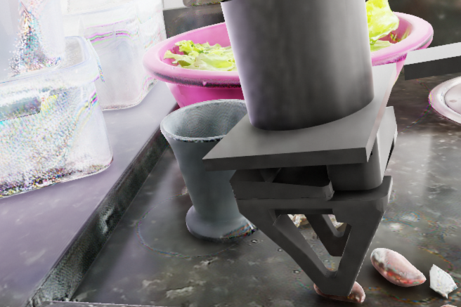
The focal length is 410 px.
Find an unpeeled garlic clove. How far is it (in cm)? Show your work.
Pixel: (410, 275)
Opposite edges: (374, 249), (414, 285)
Size in pixels = sqrt((414 - 374)**2 + (285 - 249)**2) = 54 px
Physical size ~ 3.1 cm
Depth = focal length * physical size / size in pixels = 410 * 3.1 / 54 = 23.5 cm
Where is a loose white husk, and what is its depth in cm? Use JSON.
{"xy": [440, 283], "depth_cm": 24.0}
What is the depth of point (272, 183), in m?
0.178
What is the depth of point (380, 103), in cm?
16.9
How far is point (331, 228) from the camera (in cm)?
24.4
